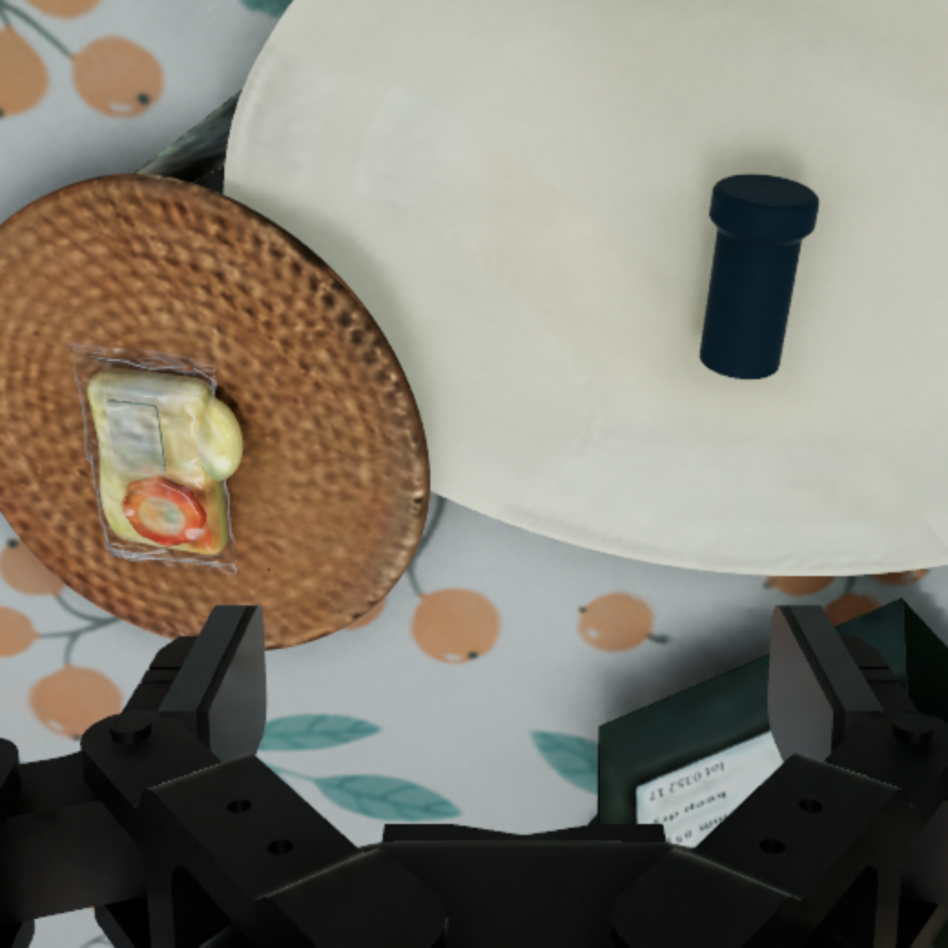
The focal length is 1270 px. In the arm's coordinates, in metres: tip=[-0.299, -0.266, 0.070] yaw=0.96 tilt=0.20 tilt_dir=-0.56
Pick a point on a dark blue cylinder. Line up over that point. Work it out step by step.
Dark blue cylinder: pixel (777, 219)
Where the gripper would land: (506, 300)
Error right in the image ≈ 0.065 m
Error up in the image ≈ 0.032 m
Image right, in the arm's axes = (cos(yaw), sin(yaw)) = (cos(0.96), sin(0.96)) = (0.574, 0.819)
Image up, in the arm's axes = (-sin(yaw), cos(yaw)) = (-0.819, 0.574)
Move = error right × image right + error up × image up = 0.065 × (0.574, 0.819) + 0.032 × (-0.819, 0.574) = (0.011, 0.072) m
New position = tip + move = (-0.299, -0.266) + (0.011, 0.072) = (-0.288, -0.194) m
Length of the move = √(0.011² + 0.072²) = 0.073 m
Lined up before moving (within 0.02 m)? 0.073 ≥ 0.02, so no
